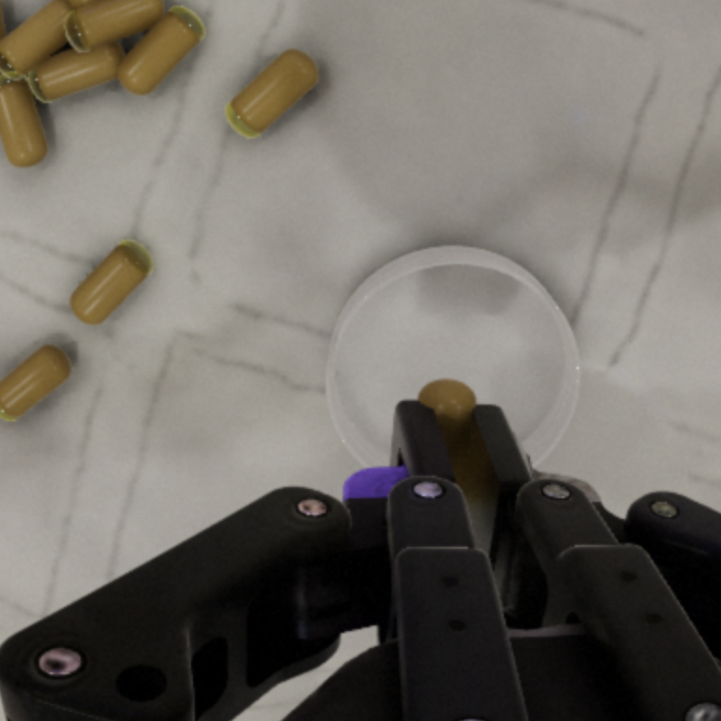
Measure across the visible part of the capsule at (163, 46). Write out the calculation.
Physical size ≈ 2.7 cm
Endpoints: (125, 87), (196, 13)
Size in the image = sqrt((196 - 125)^2 + (87 - 13)^2) = 103 px
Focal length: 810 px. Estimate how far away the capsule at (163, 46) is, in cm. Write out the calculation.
Depth = focal length * physical size / size in the image = 810 * 2.7 / 103 = 21.2 cm
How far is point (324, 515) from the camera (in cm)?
11.8
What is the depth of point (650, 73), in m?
0.190
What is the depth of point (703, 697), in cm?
7.2
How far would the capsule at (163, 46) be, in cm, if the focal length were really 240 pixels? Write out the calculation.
Depth = focal length * physical size / size in the image = 240 * 2.7 / 103 = 6.3 cm
